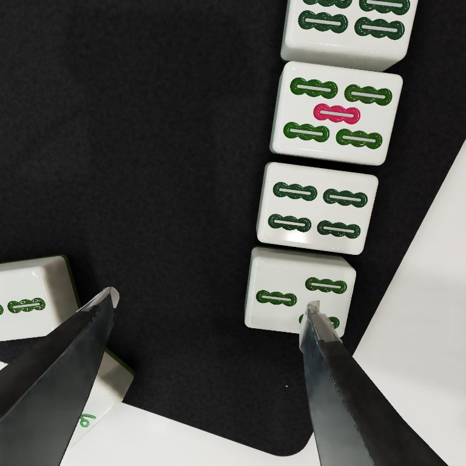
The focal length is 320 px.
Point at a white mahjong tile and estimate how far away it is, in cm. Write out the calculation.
Location: (301, 196)
Opposite edges: (259, 201), (370, 215)
Apparent size = √((370 − 259)² + (215 − 201)²) = 112 px
Actual size ≈ 4.5 cm
Distance from the camera = focal length × actual size / apparent size = 320 × 4.5 / 112 = 12.9 cm
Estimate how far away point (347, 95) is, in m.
0.119
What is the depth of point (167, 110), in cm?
14.3
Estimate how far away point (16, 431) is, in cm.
7.0
